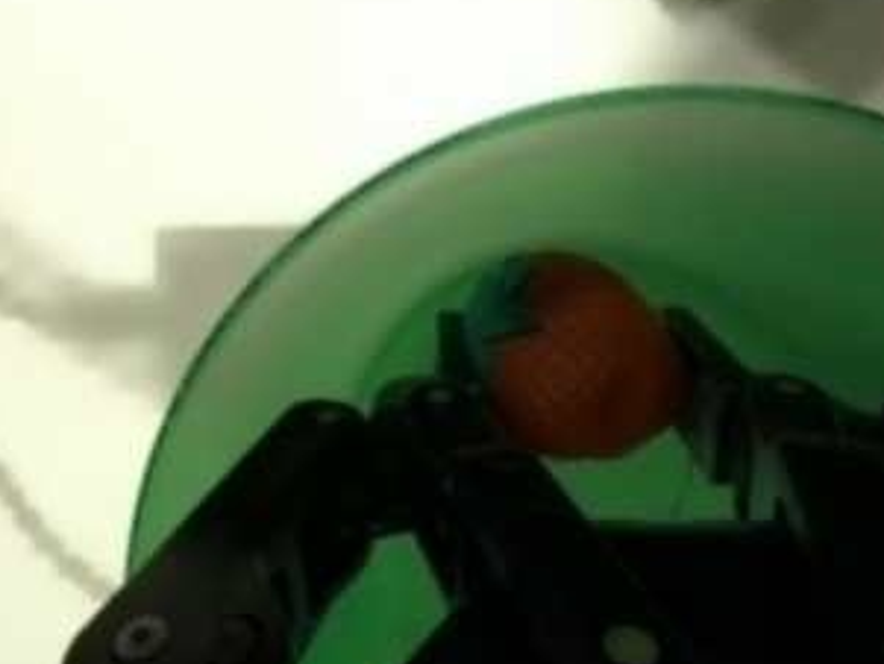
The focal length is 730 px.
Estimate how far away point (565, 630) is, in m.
0.069
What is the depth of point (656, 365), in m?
0.137
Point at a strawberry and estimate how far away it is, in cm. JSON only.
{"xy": [527, 342], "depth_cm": 13.5}
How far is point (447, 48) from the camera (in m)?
0.174
